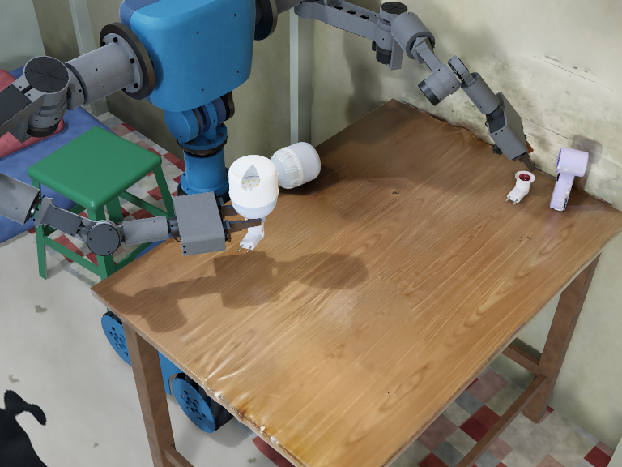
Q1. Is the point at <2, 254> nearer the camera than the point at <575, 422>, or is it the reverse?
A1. The point at <575, 422> is closer.

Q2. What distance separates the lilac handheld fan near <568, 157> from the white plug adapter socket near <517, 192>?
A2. About 0.17 metres apart.

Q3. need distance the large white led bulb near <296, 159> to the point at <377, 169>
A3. Close to 0.23 metres.

